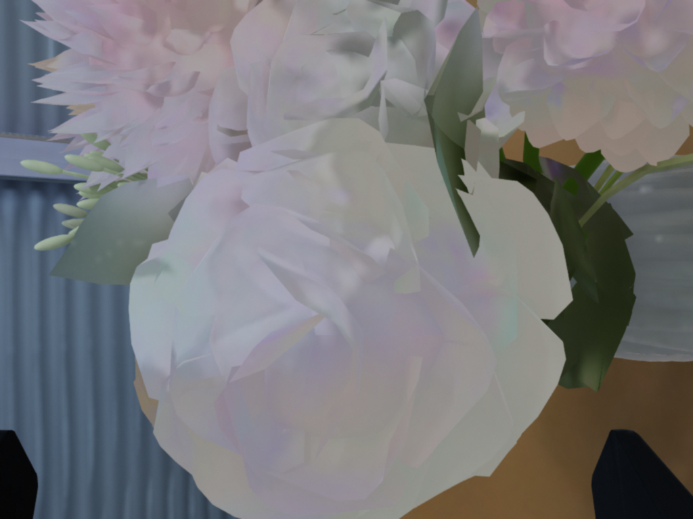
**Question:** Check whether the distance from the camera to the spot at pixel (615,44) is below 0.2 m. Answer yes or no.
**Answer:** yes

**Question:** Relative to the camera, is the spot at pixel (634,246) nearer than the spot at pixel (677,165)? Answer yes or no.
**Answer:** no

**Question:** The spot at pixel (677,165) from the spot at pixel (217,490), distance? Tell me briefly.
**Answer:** Somewhere around 0.083 m.

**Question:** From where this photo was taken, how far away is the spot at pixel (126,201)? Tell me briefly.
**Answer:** Estimated at 0.151 m.

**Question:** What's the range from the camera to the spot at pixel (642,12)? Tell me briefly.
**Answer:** About 0.102 m.

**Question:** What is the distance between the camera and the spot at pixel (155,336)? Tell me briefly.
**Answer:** Looks like 0.123 m.

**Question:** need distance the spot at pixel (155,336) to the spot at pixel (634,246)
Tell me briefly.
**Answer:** Close to 0.135 m.

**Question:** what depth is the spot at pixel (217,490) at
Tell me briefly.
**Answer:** Around 0.119 m.

